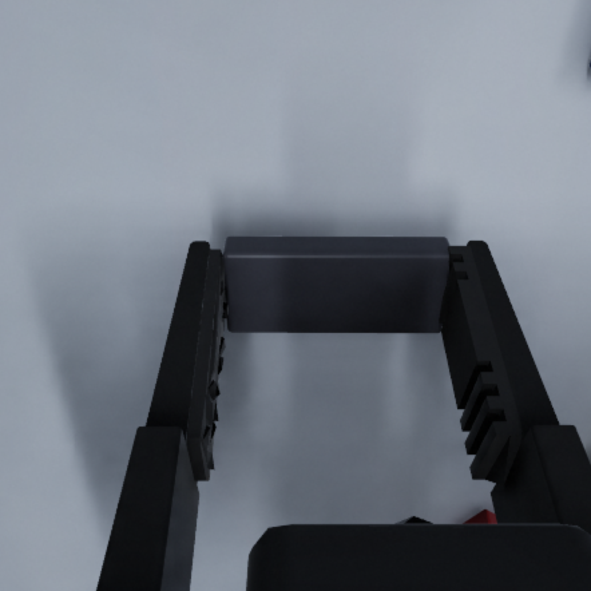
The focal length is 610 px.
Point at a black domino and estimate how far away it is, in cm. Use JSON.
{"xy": [404, 286], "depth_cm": 11.5}
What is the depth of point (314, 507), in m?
0.201
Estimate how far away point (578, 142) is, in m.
0.134
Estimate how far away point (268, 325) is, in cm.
12.0
